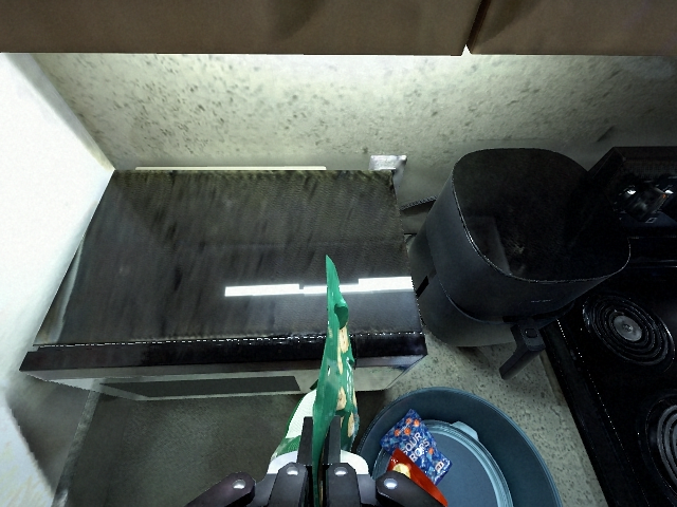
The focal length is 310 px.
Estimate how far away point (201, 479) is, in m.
0.530
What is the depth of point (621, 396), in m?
0.580
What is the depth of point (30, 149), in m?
0.402
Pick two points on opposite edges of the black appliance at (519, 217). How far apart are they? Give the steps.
Physical size ≈ 29.5 cm
Opposite edges: (519, 147), (519, 315)
Size in pixels = 315 − 147 = 168 px
